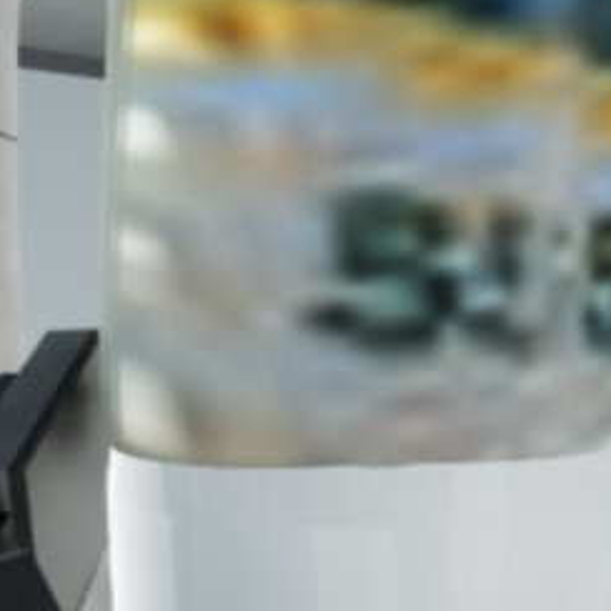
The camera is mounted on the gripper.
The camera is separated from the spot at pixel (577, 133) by 4.8 inches.
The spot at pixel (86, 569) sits 5.7 inches from the camera.
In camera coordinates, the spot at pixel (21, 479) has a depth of 4.8 inches.
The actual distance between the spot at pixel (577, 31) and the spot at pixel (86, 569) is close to 2.9 inches.
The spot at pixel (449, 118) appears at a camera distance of 4.7 inches.
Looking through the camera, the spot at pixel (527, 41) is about 4.7 inches away.
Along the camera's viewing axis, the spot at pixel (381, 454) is 4.7 inches out.
